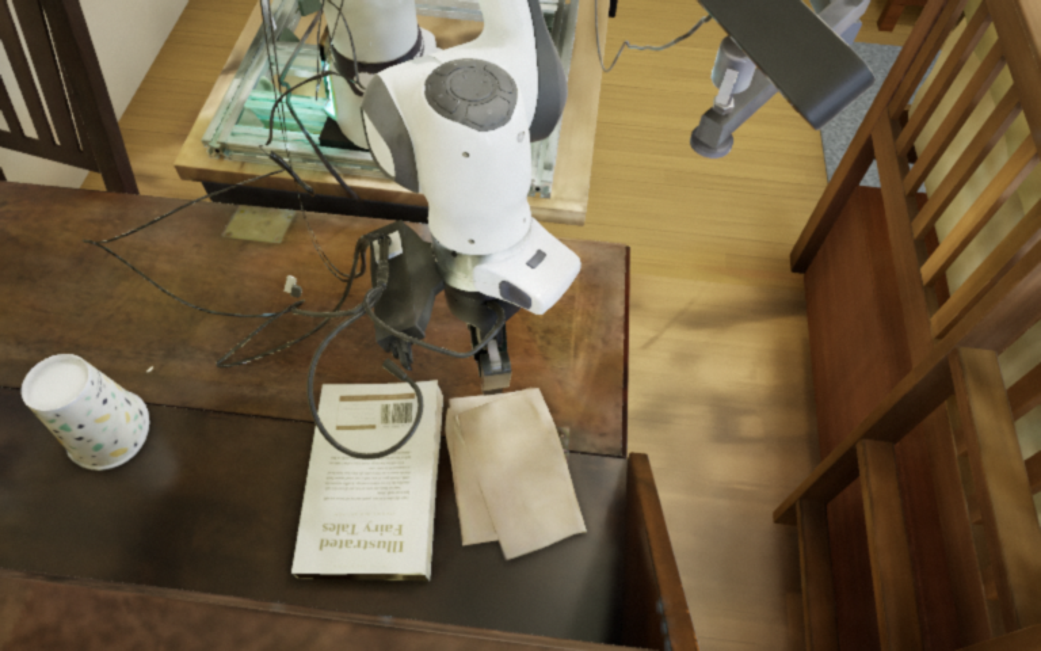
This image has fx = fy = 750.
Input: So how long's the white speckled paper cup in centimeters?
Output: ~13.0 centimeters
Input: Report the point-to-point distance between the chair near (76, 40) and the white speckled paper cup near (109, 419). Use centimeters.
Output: ~70.9 centimeters
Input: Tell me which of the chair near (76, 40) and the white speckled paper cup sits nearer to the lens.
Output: The white speckled paper cup
